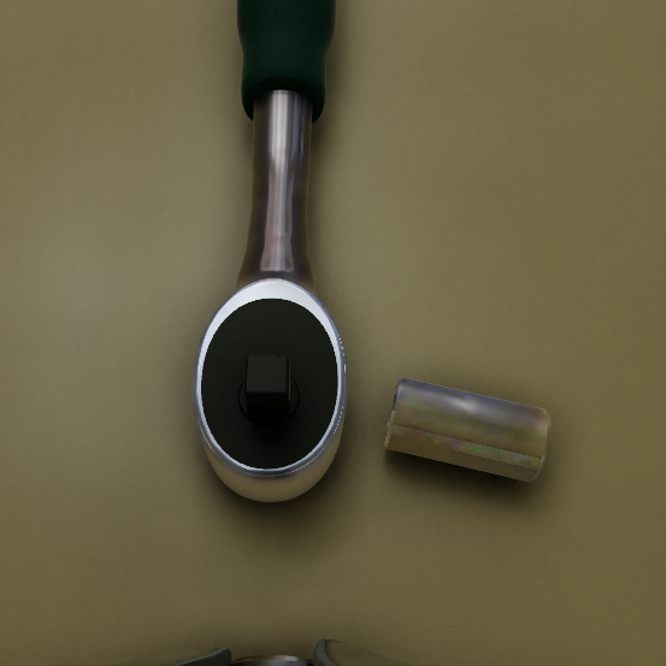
[request] camera to the green handled ratchet wrench @ (286, 25) distance pls
A rough figure will do.
[reply] Estimated at 15 cm.
[request] How far off is the spot at (624, 354) from the short socket @ (497, 436)? A rough figure will do.
[reply] About 4 cm apart.
[request] The spot at (523, 348) closer than the short socket @ (497, 436)? Reply YES or NO.
[reply] NO
